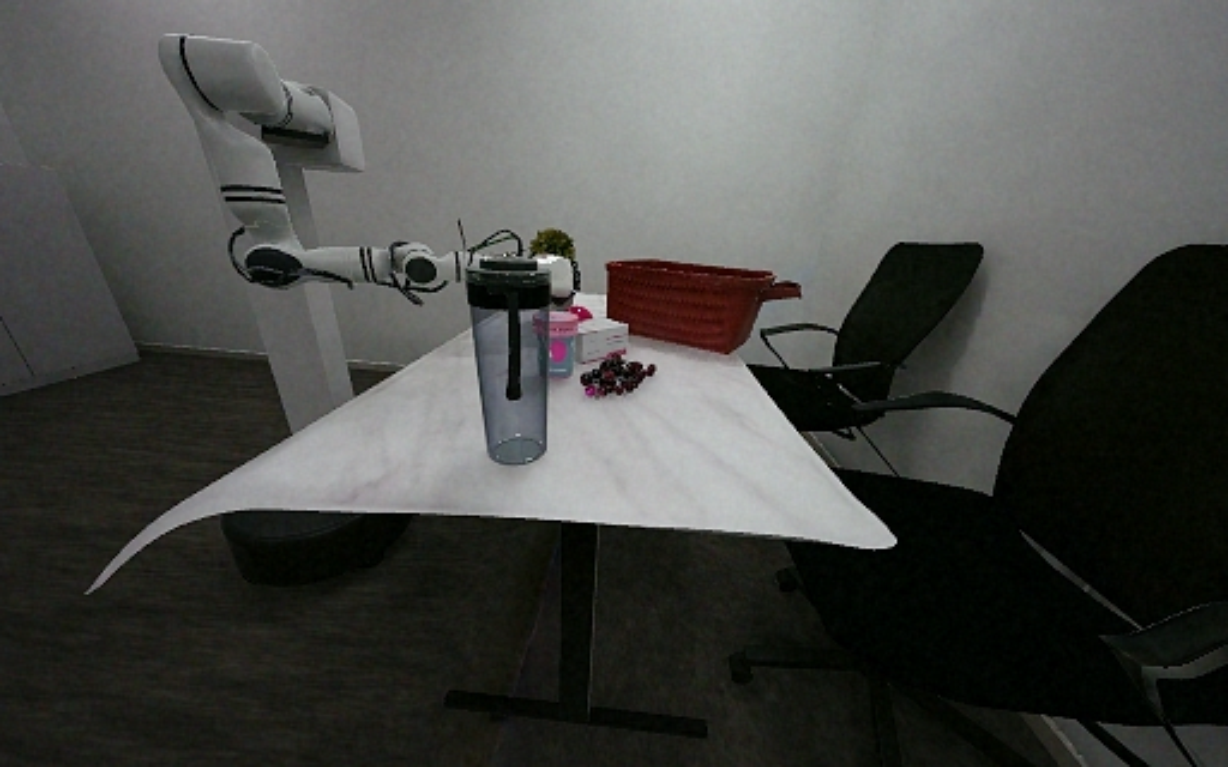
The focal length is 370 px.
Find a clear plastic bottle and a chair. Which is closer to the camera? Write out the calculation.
Clear plastic bottle: at (519, 348), depth: about 33.9 cm
Chair: at (1090, 425), depth: about 68.8 cm
Depths: 33.9 < 68.8
Closer to the camera: clear plastic bottle
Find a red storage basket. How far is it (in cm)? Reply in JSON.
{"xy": [643, 303], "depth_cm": 87.9}
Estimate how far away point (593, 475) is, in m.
0.399
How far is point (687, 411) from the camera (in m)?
0.557
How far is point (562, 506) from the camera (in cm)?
35.2
